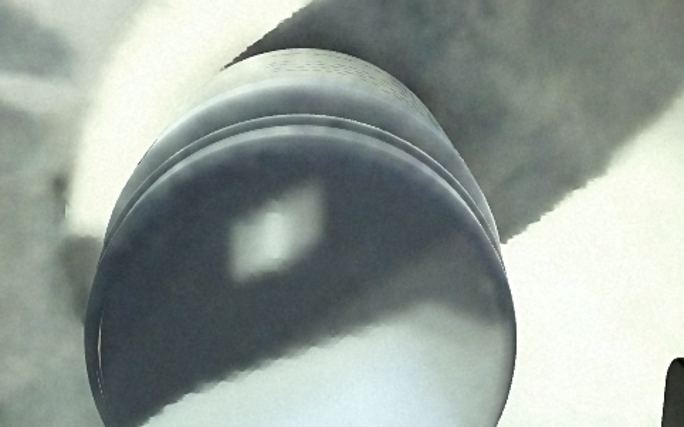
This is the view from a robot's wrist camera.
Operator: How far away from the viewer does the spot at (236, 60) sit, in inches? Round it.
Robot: Roughly 6 inches
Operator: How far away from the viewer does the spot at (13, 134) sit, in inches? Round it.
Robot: Roughly 6 inches
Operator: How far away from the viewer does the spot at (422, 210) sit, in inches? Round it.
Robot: Roughly 4 inches
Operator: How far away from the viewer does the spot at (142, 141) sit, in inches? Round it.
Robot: Roughly 7 inches
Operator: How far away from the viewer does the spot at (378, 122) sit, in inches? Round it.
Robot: Roughly 5 inches
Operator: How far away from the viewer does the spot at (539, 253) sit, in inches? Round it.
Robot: Roughly 7 inches
